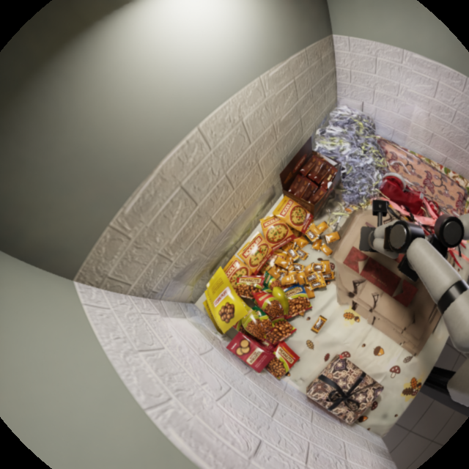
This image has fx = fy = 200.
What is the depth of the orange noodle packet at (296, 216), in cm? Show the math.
Physical size ≈ 12.5 cm
Edge pixels: (278, 204), (309, 224)
Size in the image = √((309 - 278)² + (224 - 204)²) = 37 px
Distance from the camera = focal length · physical size / size in the image = 200 · 12.5 / 37 = 67.6 cm
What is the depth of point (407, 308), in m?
0.46
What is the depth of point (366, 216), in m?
0.62
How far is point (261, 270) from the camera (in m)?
0.67
